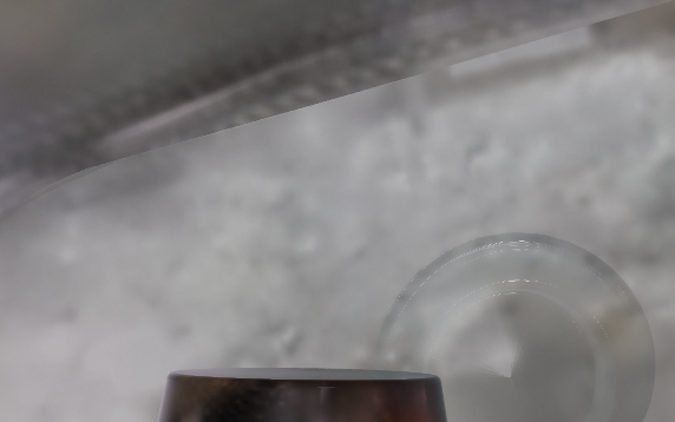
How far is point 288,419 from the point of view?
137 mm

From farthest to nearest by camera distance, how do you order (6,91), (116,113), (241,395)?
(116,113) → (6,91) → (241,395)

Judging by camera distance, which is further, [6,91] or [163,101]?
[163,101]

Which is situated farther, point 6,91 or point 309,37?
point 309,37

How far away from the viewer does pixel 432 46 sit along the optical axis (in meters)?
0.227

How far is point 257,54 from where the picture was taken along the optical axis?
0.219 metres

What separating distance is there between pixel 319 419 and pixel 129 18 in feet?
0.395

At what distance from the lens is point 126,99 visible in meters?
0.215

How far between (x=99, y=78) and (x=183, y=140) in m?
0.035

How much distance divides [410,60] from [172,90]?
0.272 feet

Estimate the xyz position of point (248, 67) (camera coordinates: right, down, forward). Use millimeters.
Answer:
(-31, -49, 221)

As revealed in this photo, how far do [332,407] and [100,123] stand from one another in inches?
5.21

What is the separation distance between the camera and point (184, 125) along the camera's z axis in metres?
0.224

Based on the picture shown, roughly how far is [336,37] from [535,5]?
71 mm

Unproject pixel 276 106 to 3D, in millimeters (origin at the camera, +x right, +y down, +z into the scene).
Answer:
(-21, -37, 226)

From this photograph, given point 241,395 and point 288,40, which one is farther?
point 288,40

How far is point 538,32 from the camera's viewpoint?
22.7 centimetres

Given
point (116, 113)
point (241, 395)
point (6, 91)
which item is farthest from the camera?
point (116, 113)

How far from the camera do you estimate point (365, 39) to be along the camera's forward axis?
224mm

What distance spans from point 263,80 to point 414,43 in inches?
2.16

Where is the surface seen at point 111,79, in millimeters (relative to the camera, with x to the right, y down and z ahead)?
(-72, -42, 205)

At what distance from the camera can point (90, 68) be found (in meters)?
0.195

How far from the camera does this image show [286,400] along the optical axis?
0.139 meters
